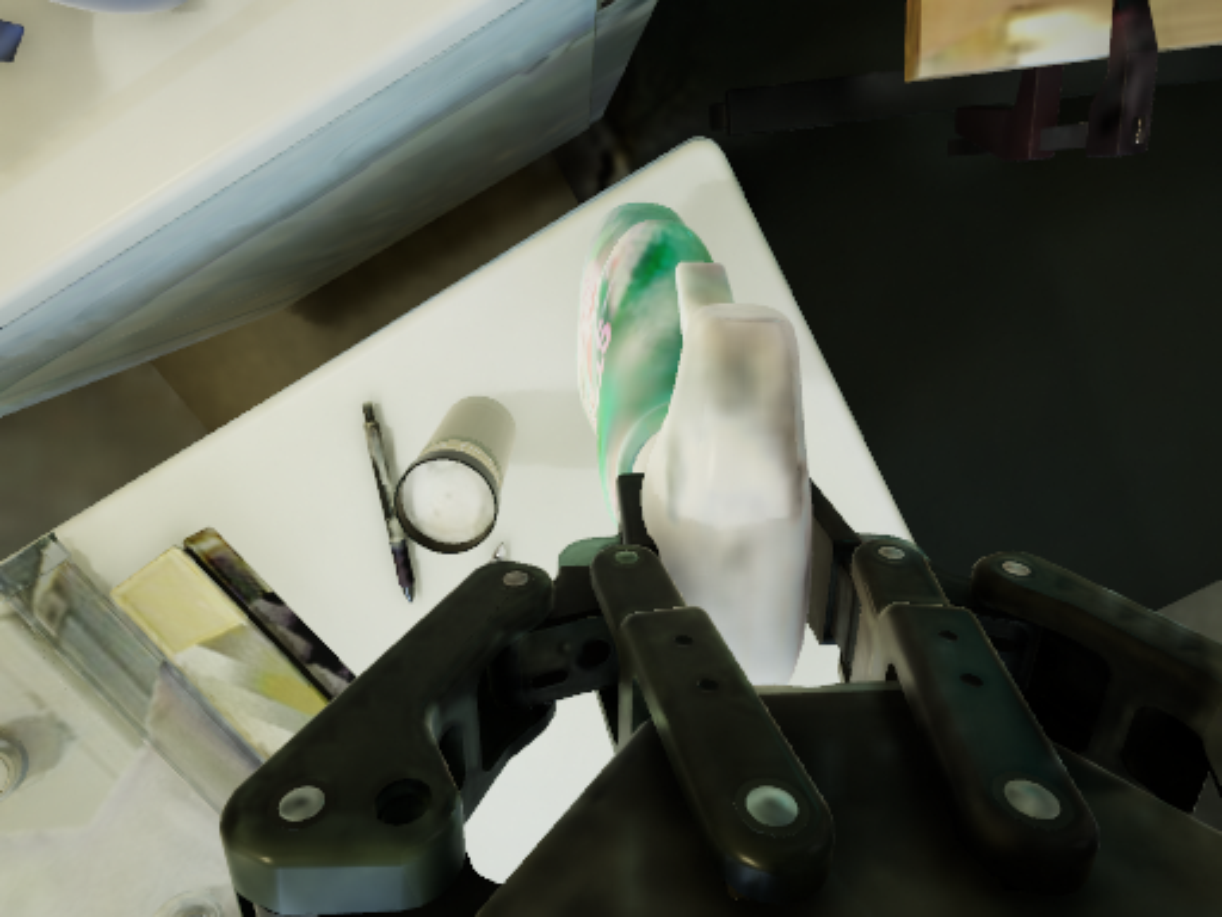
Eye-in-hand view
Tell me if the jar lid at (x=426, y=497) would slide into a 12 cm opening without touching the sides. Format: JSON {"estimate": true}
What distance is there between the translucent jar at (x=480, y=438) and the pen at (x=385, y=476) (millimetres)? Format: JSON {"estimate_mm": 110}
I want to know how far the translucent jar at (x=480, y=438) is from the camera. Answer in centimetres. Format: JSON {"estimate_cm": 39.2}
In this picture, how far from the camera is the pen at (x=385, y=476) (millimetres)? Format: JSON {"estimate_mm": 469}
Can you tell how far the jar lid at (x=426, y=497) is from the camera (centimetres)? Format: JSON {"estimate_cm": 36.9}
